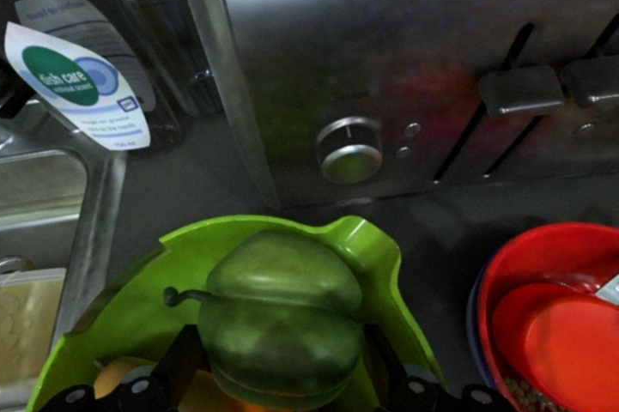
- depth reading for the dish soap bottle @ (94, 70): 185 millimeters.
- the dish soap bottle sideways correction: 133 millimeters left.
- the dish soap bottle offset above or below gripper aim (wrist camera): 159 millimeters up.
